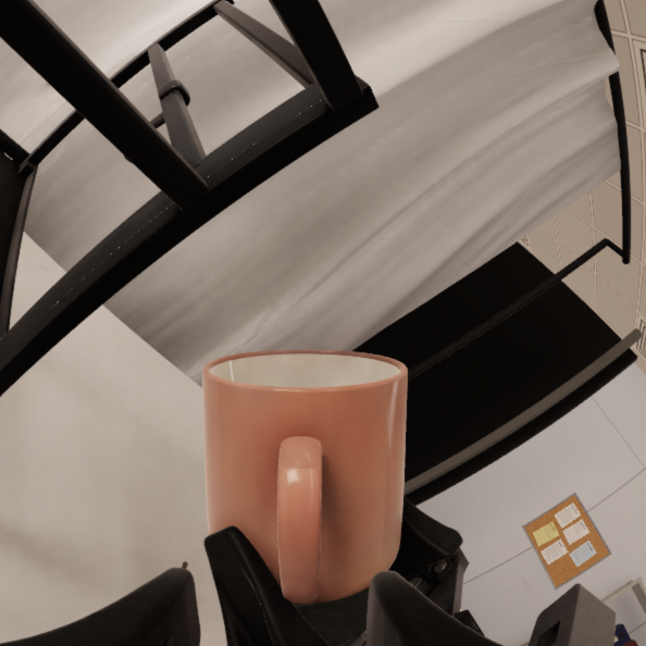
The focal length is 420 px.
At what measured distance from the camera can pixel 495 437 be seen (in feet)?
5.390

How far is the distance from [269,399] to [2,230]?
0.787ft

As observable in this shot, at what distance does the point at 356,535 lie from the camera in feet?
0.446

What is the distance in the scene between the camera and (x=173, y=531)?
17.90 inches

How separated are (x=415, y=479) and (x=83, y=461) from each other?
1.564m

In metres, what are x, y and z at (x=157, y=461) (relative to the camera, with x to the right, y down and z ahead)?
(-0.216, 0.184, 0.509)

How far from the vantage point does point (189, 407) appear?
66.5cm

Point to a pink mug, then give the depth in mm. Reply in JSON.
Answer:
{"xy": [337, 507], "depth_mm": 133}

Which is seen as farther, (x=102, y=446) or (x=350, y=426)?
(x=102, y=446)

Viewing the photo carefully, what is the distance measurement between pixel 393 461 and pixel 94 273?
13.0 centimetres

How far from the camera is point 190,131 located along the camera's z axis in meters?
0.159

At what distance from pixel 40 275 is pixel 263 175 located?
1.616ft

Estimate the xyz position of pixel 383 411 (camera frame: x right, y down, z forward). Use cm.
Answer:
(2.0, 3.0, 13.9)

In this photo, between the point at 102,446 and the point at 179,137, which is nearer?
the point at 179,137

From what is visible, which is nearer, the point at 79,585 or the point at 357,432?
the point at 357,432

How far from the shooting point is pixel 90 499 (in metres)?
0.369

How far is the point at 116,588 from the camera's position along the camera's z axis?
12.79 inches

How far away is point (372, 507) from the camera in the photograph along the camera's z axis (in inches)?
5.48
